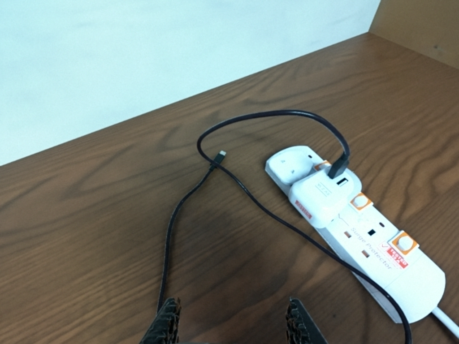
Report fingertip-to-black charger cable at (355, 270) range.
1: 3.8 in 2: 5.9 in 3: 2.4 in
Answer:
2
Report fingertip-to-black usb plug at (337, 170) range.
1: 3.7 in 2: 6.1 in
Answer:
2
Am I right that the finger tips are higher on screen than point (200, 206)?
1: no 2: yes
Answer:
1
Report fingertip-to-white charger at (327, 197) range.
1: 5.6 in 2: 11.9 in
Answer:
1
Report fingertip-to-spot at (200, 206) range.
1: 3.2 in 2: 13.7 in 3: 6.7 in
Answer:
3
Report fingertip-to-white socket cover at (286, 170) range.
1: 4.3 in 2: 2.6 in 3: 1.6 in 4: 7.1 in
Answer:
4
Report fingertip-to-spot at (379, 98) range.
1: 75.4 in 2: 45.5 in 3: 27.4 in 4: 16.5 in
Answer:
4
